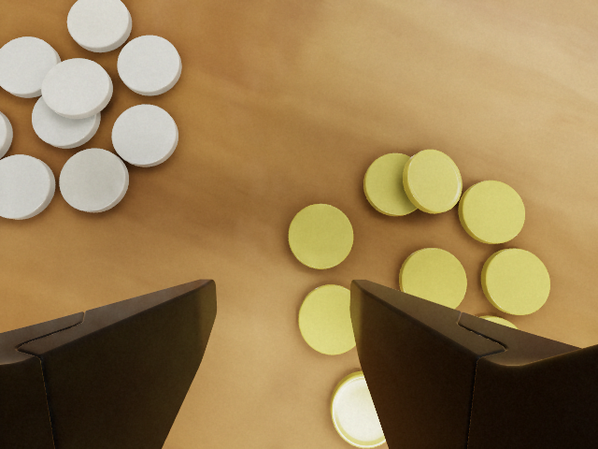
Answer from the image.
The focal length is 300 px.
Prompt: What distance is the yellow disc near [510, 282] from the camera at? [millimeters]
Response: Approx. 129 mm

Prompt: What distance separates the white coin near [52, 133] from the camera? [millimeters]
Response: Approx. 133 mm

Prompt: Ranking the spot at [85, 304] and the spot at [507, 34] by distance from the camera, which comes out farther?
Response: The spot at [507, 34]

